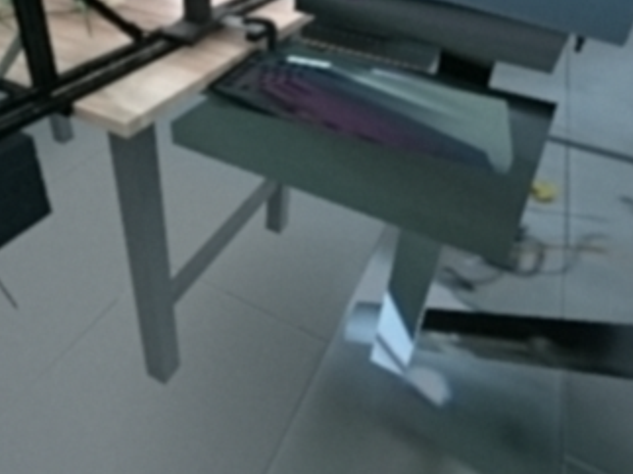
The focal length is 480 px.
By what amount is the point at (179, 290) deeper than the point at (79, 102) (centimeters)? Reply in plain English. In this image, the point at (179, 290) is behind the point at (79, 102) by roughly 50.7 centimeters.
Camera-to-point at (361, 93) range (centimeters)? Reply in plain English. In camera coordinates, the point at (361, 93) has a depth of 66.0 centimeters.
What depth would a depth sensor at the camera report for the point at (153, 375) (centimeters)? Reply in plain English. The distance between the lens and the point at (153, 375) is 133.4 centimeters.
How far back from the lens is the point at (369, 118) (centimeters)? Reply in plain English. The point at (369, 118) is at a depth of 61.0 centimeters.
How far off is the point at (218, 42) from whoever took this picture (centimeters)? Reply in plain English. The point at (218, 42) has a depth from the camera of 95.3 centimeters.
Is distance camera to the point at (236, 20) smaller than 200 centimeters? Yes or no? yes
